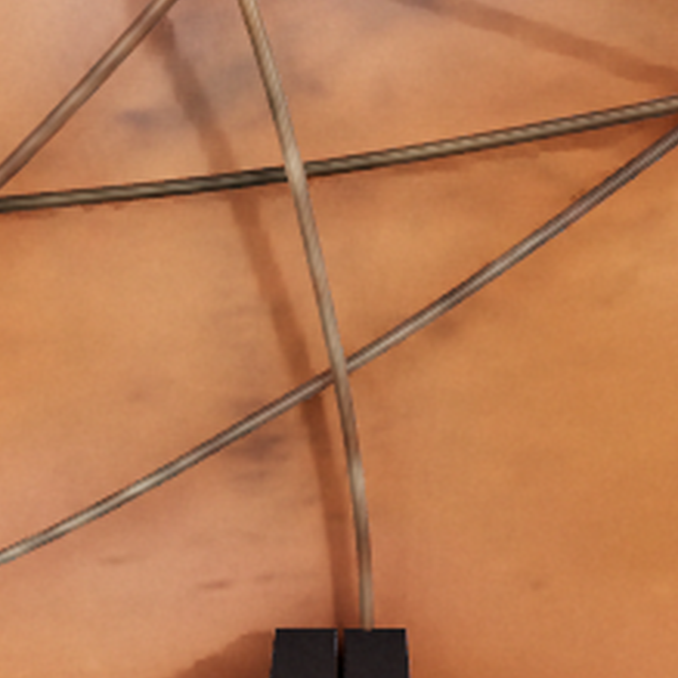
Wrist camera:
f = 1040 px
The surface at x=657, y=329 appears at a camera distance of 12.4cm.
The surface at x=654, y=72 appears at a camera distance of 11.7cm.
The surface at x=109, y=407 appears at a camera distance of 12.8cm.
The surface at x=617, y=196 appears at a camera distance of 12.0cm.
The surface at x=208, y=586 appears at a camera distance of 13.4cm.
The surface at x=38, y=465 appears at a camera distance of 13.0cm.
